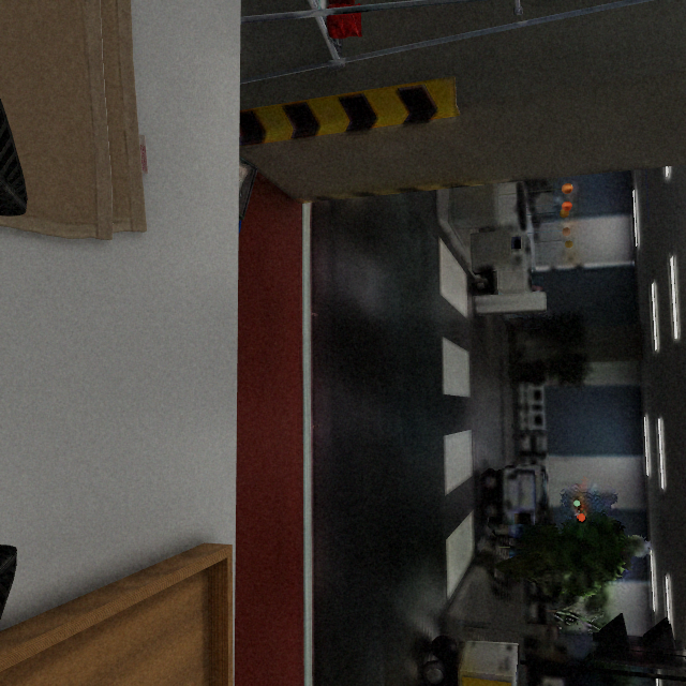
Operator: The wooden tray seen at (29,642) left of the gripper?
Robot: Yes.
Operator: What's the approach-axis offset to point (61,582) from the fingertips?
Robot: Approximately 21.6 cm.
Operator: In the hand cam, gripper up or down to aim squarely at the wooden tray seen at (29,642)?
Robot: Down.
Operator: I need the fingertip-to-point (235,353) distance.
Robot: Approximately 43.4 cm.
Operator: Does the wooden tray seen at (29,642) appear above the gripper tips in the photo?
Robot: No.
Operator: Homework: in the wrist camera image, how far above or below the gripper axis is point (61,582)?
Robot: 11.8 cm down.
